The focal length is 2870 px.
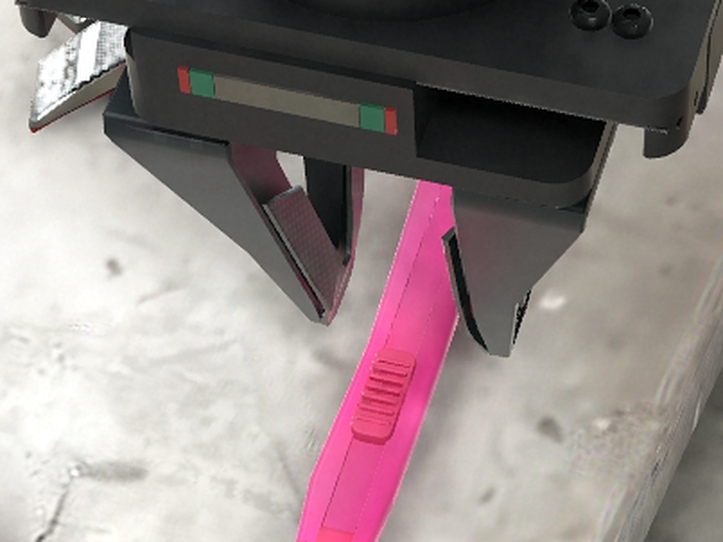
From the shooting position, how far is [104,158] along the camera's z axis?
0.56m

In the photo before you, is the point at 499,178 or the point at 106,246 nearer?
the point at 499,178

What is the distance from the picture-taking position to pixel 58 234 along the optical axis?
54.8 cm

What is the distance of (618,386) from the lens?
0.52 meters

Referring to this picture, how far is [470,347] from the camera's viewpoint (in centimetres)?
52.9

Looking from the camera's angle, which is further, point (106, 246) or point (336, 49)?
point (106, 246)

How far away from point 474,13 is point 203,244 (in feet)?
0.49

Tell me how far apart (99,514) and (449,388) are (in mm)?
67

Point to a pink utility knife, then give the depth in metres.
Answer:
(347, 526), 0.500 metres

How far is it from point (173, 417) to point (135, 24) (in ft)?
0.40

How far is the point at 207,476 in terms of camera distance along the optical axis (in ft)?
1.69

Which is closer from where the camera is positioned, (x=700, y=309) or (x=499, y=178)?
(x=499, y=178)

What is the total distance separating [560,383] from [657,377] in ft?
0.06

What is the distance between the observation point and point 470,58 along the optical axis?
0.40 metres

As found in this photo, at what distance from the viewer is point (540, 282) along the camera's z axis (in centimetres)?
53.7

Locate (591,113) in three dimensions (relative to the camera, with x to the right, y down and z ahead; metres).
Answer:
(0.032, -0.022, 0.402)

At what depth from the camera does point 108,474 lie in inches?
20.28

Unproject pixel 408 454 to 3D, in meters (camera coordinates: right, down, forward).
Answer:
(0.008, 0.033, 0.510)
